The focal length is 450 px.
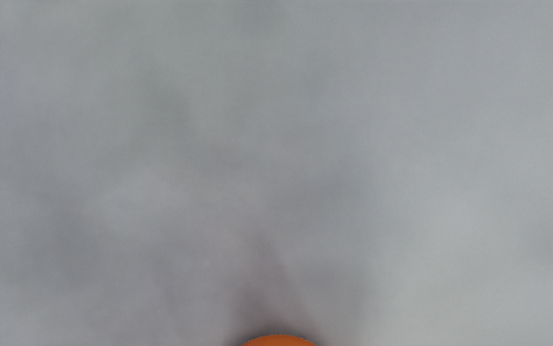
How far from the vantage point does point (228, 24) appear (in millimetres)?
209

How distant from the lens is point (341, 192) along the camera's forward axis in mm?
211

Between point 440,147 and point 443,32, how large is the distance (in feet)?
0.17

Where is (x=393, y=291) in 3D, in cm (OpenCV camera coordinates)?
(5.5, 5.5, 21.3)

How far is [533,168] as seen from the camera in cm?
21.3

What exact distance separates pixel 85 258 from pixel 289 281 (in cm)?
9.5

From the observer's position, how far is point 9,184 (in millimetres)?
208

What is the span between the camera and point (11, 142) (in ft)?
0.68

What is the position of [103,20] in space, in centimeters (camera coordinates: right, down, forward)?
(-7.9, -7.0, 20.8)

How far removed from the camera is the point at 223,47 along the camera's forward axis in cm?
20.9

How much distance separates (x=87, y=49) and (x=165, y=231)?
9.1 centimetres

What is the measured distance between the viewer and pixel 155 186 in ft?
0.69

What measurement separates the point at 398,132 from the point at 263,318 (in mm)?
107

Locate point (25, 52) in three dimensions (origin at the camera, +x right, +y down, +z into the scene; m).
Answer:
(-0.115, -0.055, 0.208)

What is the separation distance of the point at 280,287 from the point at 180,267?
47 millimetres

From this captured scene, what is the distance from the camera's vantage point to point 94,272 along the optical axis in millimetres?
209

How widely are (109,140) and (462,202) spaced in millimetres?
166

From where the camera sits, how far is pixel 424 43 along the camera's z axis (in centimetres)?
21.0
